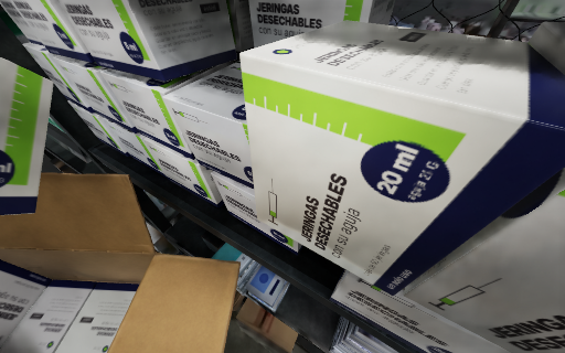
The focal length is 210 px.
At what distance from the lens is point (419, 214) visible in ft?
0.470

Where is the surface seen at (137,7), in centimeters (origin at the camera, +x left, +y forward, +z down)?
(17.4, 25.1, -20.4)

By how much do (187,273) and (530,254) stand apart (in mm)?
500

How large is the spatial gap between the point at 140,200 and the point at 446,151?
3.846 feet

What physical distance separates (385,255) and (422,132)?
5.03 inches

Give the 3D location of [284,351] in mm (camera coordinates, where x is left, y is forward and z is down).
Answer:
(-9, 1110, 931)

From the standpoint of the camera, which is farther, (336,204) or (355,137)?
(336,204)

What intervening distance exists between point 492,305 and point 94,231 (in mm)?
643

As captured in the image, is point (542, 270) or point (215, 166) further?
point (215, 166)

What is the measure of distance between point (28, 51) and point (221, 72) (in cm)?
61.6

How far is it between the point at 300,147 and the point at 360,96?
63 millimetres

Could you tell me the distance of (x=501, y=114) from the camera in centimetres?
8.8

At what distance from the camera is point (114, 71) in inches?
15.49

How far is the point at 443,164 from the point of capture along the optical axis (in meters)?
0.114

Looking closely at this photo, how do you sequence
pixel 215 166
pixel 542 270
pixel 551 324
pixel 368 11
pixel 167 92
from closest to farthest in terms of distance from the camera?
pixel 542 270 < pixel 551 324 < pixel 368 11 < pixel 167 92 < pixel 215 166

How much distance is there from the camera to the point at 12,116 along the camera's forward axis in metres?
0.248

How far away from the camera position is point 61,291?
0.640m

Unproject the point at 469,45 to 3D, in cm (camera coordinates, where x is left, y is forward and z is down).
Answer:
(-14.4, 16.0, -10.0)

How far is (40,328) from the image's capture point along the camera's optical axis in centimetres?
57.7

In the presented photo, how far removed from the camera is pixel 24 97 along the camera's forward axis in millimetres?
258

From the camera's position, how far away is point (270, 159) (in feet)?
0.659

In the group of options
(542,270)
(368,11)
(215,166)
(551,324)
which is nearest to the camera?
(542,270)

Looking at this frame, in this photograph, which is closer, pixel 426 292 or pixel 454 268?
pixel 454 268
